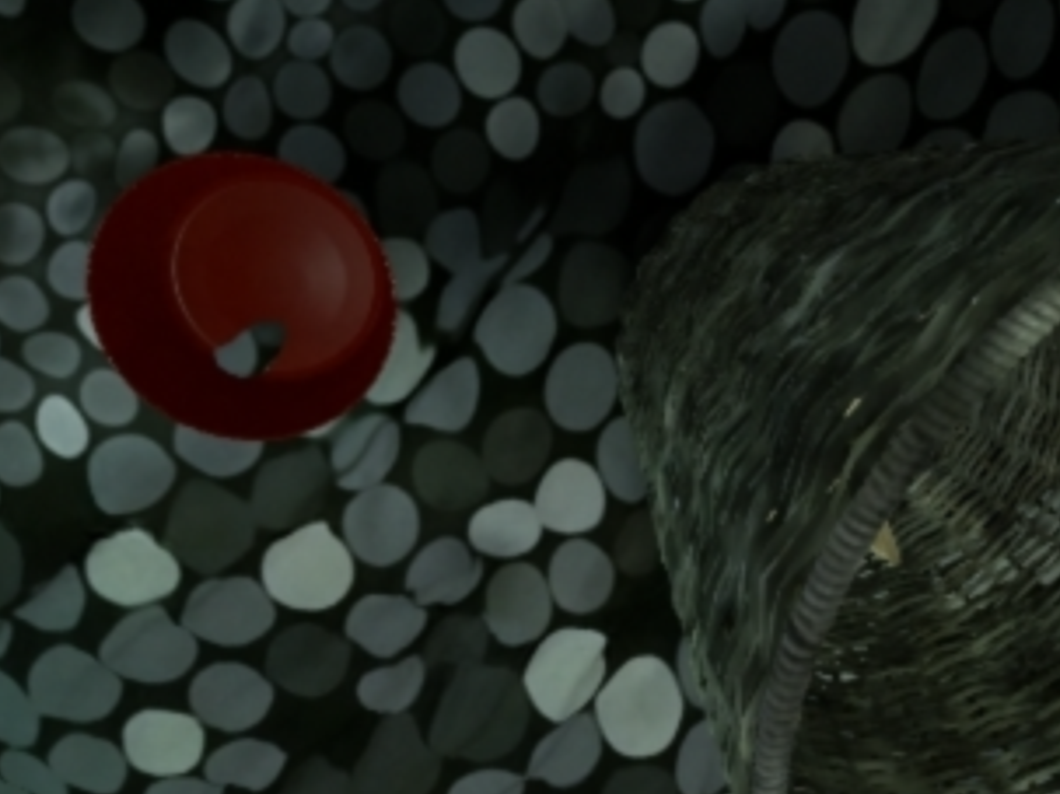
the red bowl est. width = 0.12 m
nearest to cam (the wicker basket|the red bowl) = the wicker basket
